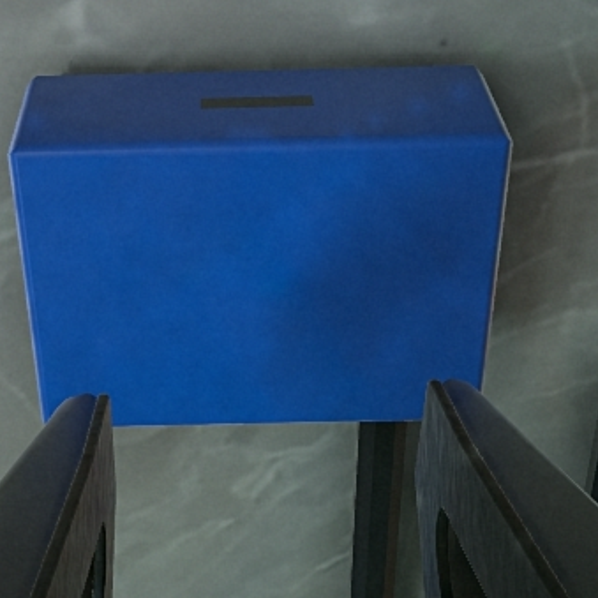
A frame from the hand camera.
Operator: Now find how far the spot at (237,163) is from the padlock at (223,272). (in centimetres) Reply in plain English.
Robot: Around 1.6 cm, point to point.
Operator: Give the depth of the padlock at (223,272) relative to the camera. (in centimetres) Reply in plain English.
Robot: Depth: 15.5 cm.
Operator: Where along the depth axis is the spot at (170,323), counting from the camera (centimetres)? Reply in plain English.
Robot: Roughly 15.9 cm.
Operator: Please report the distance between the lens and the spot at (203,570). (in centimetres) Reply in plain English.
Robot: Around 21.0 cm.
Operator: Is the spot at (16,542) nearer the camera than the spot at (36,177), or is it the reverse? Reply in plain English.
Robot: I'd say the spot at (16,542).
